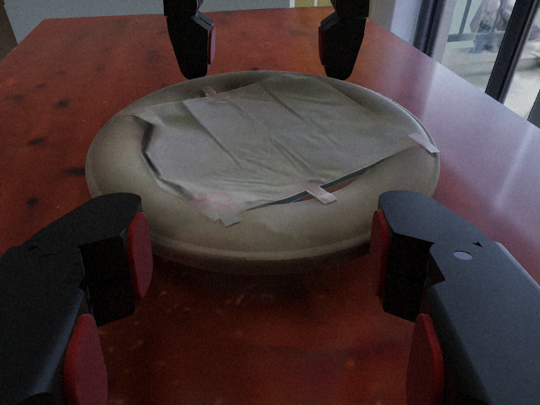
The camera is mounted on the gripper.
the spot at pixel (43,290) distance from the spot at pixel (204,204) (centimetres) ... 10.7
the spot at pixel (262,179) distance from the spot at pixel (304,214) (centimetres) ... 4.3
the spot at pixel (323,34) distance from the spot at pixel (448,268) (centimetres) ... 28.2
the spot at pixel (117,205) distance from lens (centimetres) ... 18.3
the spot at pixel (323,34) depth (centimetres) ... 35.5
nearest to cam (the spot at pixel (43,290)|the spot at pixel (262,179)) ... spot at pixel (43,290)
